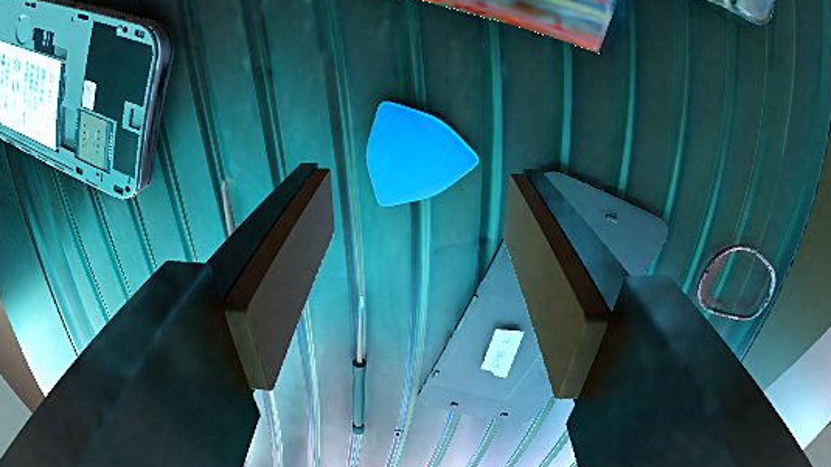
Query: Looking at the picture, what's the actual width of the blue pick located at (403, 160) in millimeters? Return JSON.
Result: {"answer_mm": 27}
